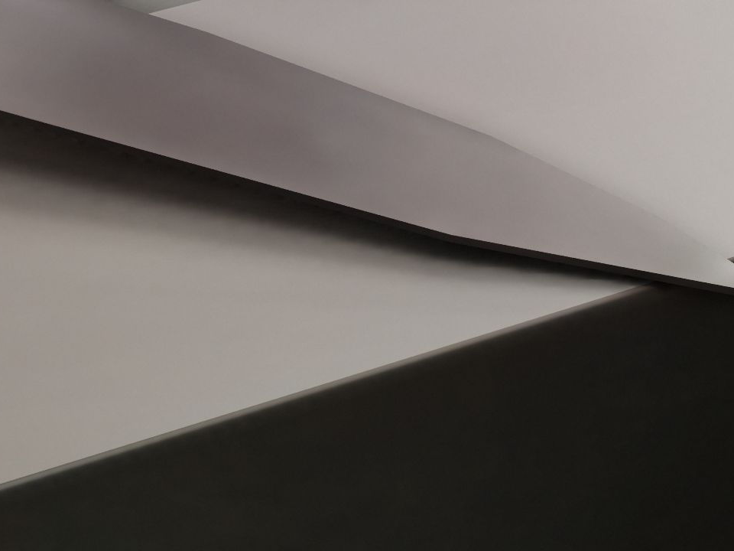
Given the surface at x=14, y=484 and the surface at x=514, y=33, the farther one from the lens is the surface at x=514, y=33.
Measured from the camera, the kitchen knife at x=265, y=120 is 41.6 centimeters away.
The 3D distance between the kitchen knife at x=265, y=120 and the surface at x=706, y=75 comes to 7.7 centimeters.
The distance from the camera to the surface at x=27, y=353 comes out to 38.6 centimeters.
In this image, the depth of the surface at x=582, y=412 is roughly 40.7 centimeters.
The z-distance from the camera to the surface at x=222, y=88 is 42.1 centimeters.
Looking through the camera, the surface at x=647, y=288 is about 39.9 centimeters away.
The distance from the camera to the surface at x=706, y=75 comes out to 44.1 centimeters.
